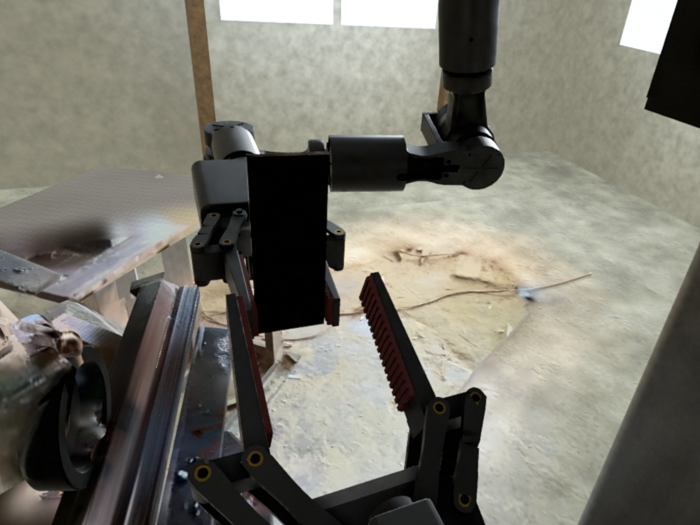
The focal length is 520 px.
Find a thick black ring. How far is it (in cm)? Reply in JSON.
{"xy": [42, 451], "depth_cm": 32.3}
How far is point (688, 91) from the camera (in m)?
0.43
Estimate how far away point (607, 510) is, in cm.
61.2
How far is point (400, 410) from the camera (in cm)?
25.8
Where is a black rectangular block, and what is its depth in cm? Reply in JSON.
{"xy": [282, 189], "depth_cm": 29.3}
